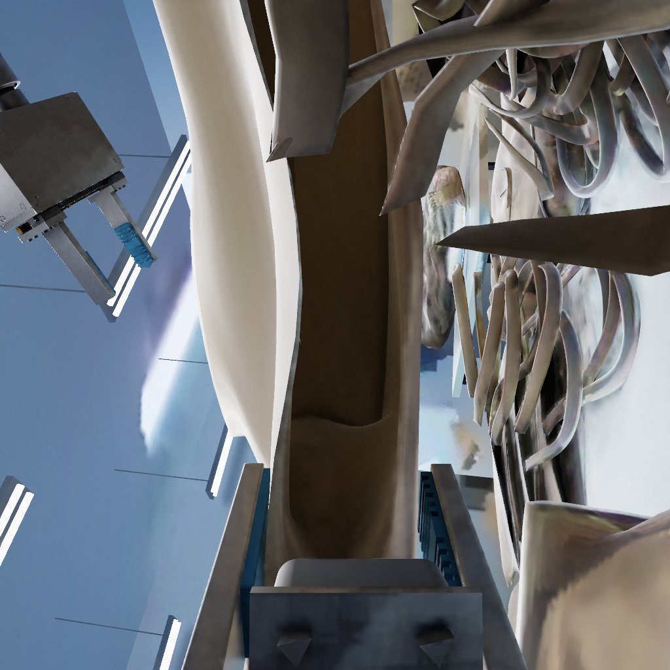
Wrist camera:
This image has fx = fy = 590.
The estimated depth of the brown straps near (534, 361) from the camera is 684 millimetres.
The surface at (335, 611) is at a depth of 69 millimetres.
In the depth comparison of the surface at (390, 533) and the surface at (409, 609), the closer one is the surface at (409, 609).
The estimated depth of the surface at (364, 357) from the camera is 372 millimetres.
